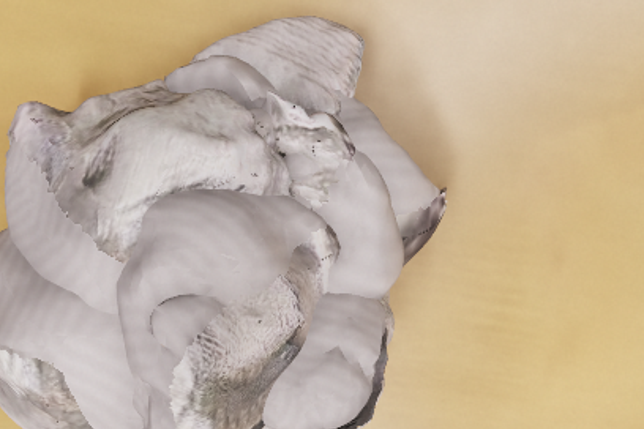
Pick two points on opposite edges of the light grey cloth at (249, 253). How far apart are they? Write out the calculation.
Real size: about 15.5 cm
Edges: (4, 170), (389, 301)
Size in the image = sqrt((389 - 4)^2 + (301 - 170)^2) = 407 px
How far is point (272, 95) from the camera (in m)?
0.344
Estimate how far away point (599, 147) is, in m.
0.425
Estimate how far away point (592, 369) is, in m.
0.448
